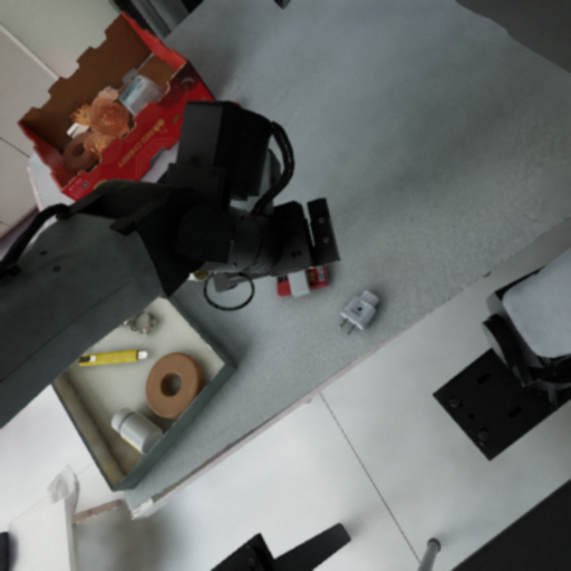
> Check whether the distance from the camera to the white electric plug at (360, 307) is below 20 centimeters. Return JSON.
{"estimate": false}
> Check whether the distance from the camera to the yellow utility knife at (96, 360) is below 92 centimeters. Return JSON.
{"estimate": true}
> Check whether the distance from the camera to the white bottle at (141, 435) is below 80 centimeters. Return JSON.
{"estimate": true}
